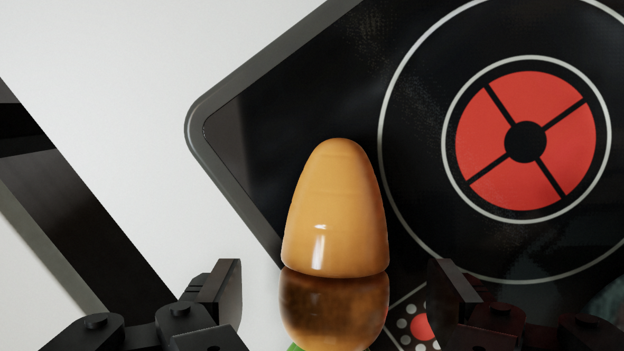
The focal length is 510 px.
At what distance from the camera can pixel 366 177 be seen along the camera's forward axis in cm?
16.0

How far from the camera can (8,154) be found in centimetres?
46.1

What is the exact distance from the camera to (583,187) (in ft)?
0.60

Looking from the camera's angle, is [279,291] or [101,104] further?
[101,104]

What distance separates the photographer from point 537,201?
0.609 ft

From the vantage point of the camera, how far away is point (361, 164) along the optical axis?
0.525 ft

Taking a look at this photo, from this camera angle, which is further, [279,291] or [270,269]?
[270,269]

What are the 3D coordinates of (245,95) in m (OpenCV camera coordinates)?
(-0.024, -0.029, 0.183)

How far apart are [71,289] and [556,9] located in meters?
0.31

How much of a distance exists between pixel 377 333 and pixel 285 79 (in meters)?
0.09

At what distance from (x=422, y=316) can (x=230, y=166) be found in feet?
0.30

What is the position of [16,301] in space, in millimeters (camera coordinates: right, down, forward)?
(-188, 80, 325)

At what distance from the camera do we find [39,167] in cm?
76.0

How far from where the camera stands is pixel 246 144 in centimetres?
18.6

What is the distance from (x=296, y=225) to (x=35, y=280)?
241 mm

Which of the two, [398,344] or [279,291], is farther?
[398,344]

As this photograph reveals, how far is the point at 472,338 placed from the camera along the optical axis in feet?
0.34
